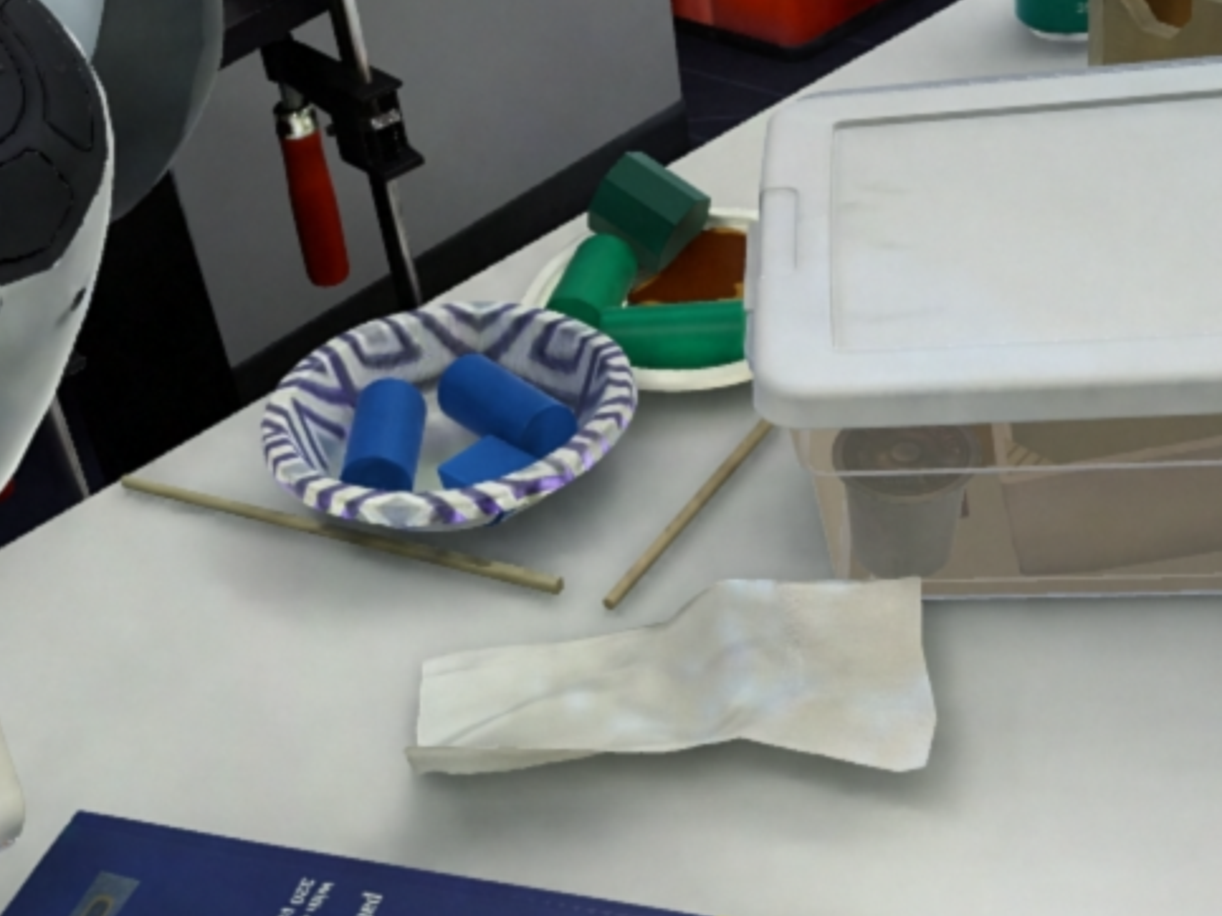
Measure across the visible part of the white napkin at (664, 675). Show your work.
True size ≈ 18.1 cm
Opposite edges: (422, 677), (928, 674)
Apparent size = √((928 - 422)² + (677 - 674)²) = 506 px
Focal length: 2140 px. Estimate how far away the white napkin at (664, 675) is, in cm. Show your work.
Distance = focal length · true size / apparent size = 2140 · 18.1 / 506 = 76.5 cm
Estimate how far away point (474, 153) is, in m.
2.368
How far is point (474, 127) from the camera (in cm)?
235.4
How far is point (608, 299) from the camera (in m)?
0.912
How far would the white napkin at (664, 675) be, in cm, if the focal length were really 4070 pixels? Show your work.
Distance = focal length · true size / apparent size = 4070 · 18.1 / 506 = 145.6 cm
